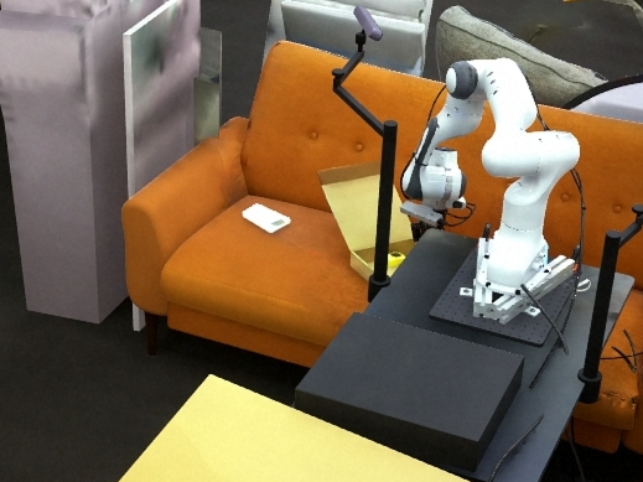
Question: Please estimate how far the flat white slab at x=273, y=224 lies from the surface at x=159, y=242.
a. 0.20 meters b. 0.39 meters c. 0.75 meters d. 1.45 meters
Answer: b. 0.39 meters

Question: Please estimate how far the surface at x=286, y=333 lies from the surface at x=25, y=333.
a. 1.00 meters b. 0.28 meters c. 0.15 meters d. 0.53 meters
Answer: a. 1.00 meters

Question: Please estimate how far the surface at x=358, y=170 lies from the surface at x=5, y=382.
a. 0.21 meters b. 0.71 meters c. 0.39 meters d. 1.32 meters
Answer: d. 1.32 meters

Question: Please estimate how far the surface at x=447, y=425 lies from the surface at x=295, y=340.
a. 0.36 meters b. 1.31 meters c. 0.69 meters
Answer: b. 1.31 meters

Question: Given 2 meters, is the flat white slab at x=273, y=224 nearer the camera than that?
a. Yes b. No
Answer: b. No

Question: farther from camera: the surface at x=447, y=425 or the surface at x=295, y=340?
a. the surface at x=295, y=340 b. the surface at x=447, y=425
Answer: a. the surface at x=295, y=340

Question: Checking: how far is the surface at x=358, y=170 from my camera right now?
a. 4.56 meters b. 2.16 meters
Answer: a. 4.56 meters

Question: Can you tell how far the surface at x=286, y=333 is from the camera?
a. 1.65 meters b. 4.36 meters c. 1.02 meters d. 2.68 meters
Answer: b. 4.36 meters

